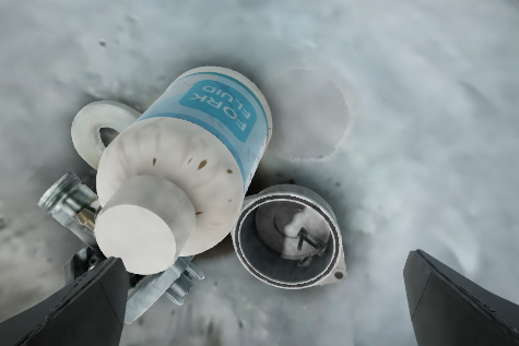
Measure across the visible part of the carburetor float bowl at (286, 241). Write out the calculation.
Actual size ≈ 5.6 cm
Edge pixels: (234, 246), (339, 228)
Size in pixels = √((339 − 234)² + (246 − 228)²) = 107 px
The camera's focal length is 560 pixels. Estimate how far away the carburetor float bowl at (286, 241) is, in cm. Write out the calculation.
Distance from the camera = focal length × actual size / size in pixels = 560 × 5.6 / 107 = 29.3 cm
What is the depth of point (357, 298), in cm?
29.4
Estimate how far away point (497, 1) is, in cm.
15.5
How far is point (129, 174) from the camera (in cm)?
19.7
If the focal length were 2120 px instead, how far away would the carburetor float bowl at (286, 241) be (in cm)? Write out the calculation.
Distance from the camera = focal length × actual size / size in pixels = 2120 × 5.6 / 107 = 111.0 cm
